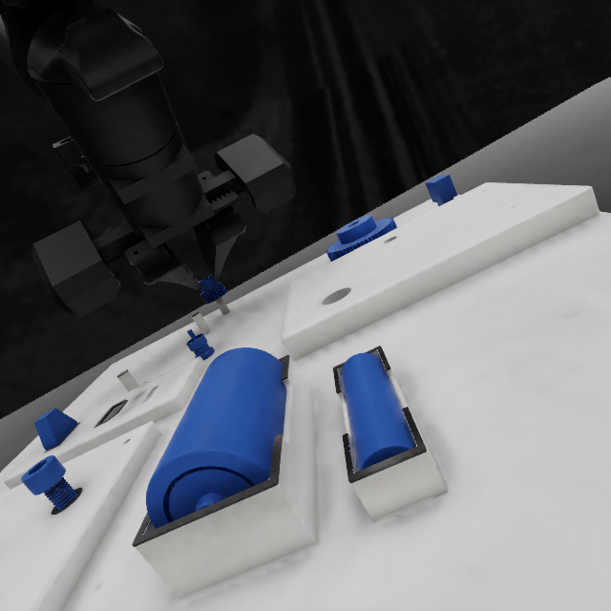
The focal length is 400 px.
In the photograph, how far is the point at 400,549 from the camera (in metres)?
0.08

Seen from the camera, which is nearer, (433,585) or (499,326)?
(433,585)

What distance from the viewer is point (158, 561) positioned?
94 mm

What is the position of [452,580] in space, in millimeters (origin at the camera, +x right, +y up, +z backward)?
(26, -49, -72)

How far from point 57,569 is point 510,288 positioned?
0.18 metres

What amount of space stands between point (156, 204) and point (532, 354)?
0.22 m

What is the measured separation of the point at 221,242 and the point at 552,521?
0.875 feet

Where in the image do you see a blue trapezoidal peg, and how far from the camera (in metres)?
(52, 432), 0.234 metres

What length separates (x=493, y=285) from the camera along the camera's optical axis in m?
0.16

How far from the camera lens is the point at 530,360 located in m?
0.11

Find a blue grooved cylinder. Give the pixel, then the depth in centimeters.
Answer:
[203,347], 27.3 centimeters

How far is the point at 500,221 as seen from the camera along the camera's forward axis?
0.18 metres

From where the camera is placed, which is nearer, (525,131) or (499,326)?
(499,326)

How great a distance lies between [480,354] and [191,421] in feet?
0.29

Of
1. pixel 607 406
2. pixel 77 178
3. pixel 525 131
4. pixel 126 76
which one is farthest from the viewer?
pixel 525 131

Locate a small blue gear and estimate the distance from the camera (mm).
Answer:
[210,283], 359 mm

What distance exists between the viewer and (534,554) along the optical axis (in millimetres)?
69

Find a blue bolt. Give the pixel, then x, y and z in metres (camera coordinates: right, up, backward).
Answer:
[64, 493], at (-0.094, -0.073, -0.156)

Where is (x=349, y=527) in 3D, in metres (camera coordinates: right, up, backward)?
(0.010, -0.052, -0.093)

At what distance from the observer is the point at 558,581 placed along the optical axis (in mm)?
64

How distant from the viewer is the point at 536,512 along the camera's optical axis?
0.07 m
